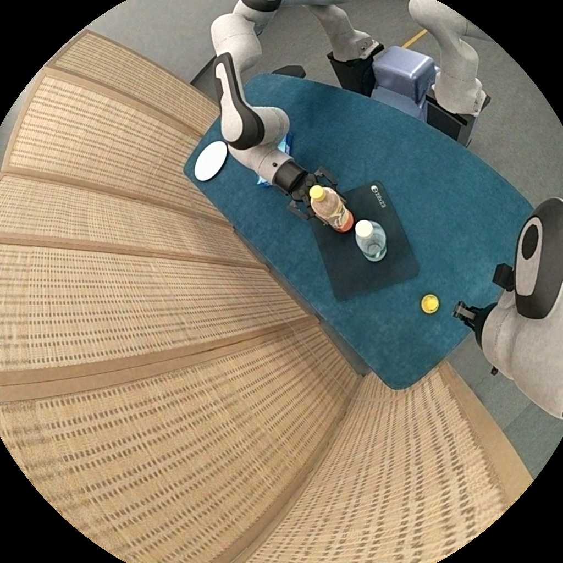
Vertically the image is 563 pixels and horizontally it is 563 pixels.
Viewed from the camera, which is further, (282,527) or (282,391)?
(282,391)

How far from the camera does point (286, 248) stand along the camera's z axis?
0.69 meters

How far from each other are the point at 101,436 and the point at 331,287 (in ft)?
2.18

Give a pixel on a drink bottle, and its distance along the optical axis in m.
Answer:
(339, 219), 0.497 m

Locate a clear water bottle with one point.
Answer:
(377, 241)

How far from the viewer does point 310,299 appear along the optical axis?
65.0 centimetres

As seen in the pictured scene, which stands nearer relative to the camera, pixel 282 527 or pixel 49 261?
pixel 282 527

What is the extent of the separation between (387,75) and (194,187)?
126.1 cm

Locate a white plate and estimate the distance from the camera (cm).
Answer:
[206,171], 90.6 cm

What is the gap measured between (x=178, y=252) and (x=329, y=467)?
1.02 metres

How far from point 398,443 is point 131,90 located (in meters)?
1.69

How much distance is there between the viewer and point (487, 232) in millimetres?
402

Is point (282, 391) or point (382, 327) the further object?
point (282, 391)

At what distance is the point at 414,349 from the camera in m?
0.50

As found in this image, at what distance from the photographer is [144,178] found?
98.9cm

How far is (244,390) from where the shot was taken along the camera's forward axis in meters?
0.60

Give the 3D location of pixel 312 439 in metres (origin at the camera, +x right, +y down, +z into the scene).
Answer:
(0.104, 0.535, 0.616)

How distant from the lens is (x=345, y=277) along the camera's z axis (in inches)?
23.62

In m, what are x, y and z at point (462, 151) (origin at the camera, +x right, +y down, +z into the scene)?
(0.535, -0.385, 0.420)

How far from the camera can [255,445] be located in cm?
47.5
